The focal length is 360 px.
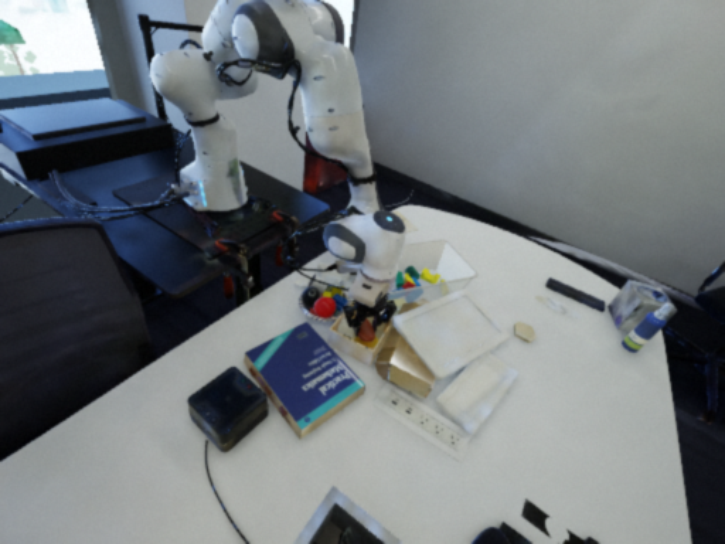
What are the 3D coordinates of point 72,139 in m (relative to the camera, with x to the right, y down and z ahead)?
(-0.910, -0.416, 1.134)

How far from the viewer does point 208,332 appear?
95.2 centimetres

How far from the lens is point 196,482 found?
2.244 ft

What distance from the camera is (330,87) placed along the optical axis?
1.981 feet

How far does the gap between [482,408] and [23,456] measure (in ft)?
3.100

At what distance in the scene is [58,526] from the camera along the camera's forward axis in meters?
0.605

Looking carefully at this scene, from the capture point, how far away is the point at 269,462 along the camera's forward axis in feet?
2.397

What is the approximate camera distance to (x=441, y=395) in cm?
87.8

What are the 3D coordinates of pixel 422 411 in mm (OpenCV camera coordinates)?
(145, 336, 869)

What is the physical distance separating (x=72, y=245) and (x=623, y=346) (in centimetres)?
156.4

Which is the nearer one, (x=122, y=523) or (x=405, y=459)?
(x=122, y=523)

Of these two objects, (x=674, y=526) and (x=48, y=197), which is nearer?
(x=674, y=526)

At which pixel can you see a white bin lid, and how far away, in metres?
(446, 346), 0.979 metres

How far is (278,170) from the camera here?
8.008ft

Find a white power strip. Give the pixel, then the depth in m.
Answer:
(400, 403), 0.877 m

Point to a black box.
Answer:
[214,405]

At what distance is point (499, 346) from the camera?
42.17 inches

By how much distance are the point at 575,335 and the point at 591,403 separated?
10.07 inches

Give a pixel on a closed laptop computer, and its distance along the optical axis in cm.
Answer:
(99, 119), 123.0 cm

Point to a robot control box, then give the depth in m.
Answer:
[48,157], 1.089 m

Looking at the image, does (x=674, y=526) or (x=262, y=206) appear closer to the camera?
(x=674, y=526)

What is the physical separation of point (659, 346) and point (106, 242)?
1648mm
